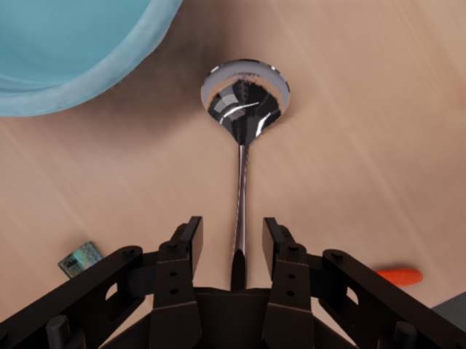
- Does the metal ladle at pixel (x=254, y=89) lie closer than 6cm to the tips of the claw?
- no
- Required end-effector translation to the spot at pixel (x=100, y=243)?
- Seen from the gripper's frame, the fingertips reach the spot at pixel (x=100, y=243) by moving 14.6cm left, 5.9cm down and 10.0cm forward.
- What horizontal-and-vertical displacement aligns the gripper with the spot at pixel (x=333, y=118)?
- In the plane perpendicular to the gripper's axis, the tool must move to align with the spot at pixel (x=333, y=118) by 9.4cm right and 7.5cm up.
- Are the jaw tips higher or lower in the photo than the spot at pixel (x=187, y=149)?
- In the photo, the jaw tips appear lower than the spot at pixel (x=187, y=149).
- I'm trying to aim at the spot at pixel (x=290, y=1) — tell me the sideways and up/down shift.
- In the wrist camera view, aligning the jaws with the spot at pixel (x=290, y=1) takes a move of 5.0cm right and 17.4cm up.
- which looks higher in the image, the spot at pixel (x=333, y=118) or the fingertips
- The spot at pixel (x=333, y=118) is higher in the image.
